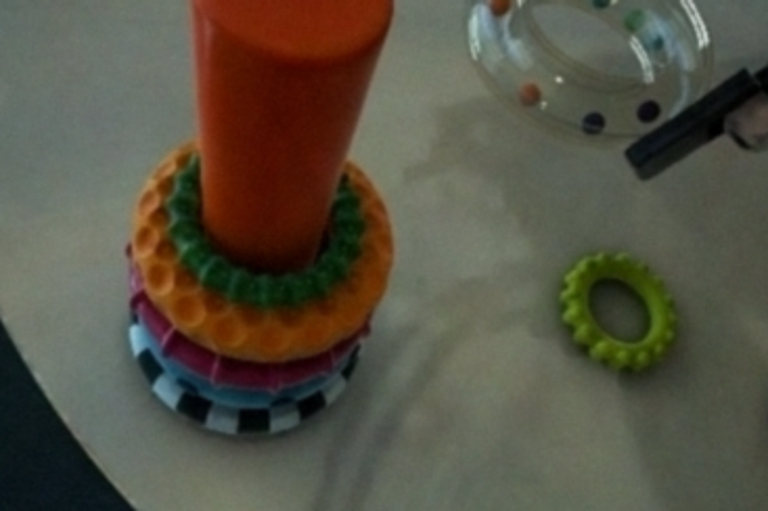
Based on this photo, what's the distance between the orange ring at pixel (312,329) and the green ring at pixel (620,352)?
~198 mm
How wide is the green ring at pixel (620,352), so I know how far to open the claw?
~65 mm
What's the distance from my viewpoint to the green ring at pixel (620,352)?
~320 mm
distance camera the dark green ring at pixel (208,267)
~181 mm
